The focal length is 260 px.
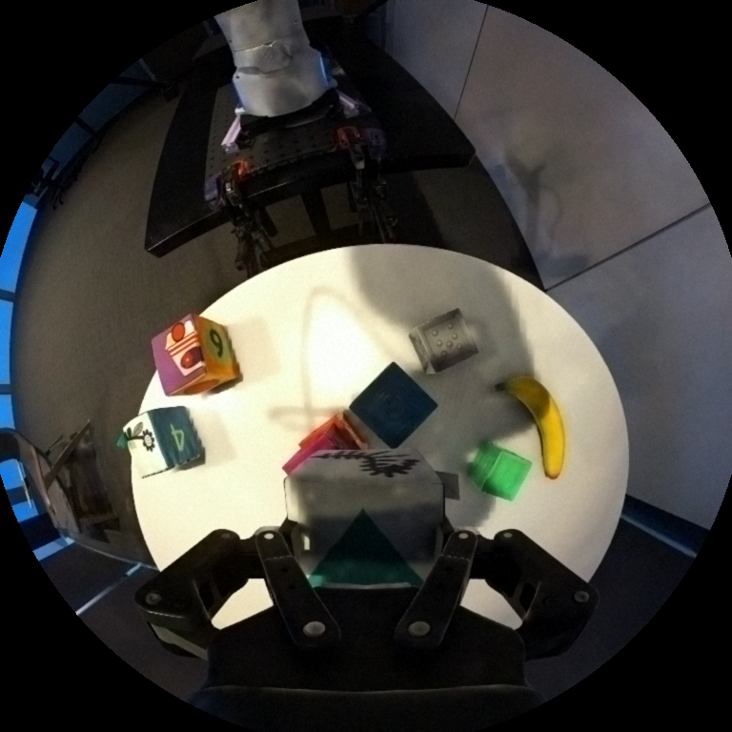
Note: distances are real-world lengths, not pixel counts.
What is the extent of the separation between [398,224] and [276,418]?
108.4cm

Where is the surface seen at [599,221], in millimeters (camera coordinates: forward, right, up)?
(572, 833, 516)

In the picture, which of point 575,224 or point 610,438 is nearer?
point 610,438

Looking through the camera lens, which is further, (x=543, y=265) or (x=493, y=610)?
(x=543, y=265)

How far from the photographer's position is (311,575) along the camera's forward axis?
0.106m

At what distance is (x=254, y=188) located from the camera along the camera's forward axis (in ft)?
1.023

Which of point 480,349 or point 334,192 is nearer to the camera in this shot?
point 480,349

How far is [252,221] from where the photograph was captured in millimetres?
350

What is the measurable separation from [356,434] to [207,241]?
1369 mm

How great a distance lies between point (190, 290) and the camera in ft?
3.613

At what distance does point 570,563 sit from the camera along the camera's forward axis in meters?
0.300

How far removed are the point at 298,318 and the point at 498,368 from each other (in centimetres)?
27.2

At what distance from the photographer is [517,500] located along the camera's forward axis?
31.2cm

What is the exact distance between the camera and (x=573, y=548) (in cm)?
30.2

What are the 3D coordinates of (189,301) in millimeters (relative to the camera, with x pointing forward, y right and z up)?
(1099, -897, 327)

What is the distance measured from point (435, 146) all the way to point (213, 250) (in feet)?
4.006

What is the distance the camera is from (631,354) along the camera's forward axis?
0.606 meters

